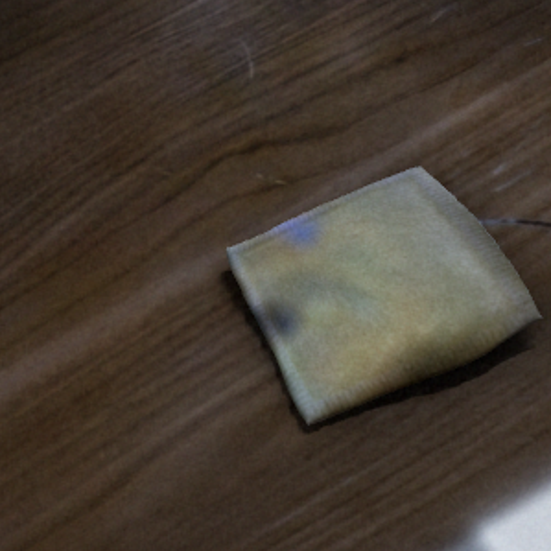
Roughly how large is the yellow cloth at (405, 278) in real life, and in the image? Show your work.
Real size ≈ 10.0 cm
Edges: (268, 342), (493, 238)
Size in the image = √((493 − 268)² + (342 − 238)²) = 248 px
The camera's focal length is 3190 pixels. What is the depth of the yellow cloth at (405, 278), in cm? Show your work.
Distance = focal length × real size ÷ size in the image = 3190 × 10.0 ÷ 248 = 128.6 cm
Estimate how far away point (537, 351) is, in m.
1.28
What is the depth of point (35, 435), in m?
1.28
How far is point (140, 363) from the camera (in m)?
1.29
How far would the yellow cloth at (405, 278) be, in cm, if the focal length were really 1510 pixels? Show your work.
Distance = focal length × real size ÷ size in the image = 1510 × 10.0 ÷ 248 = 60.9 cm
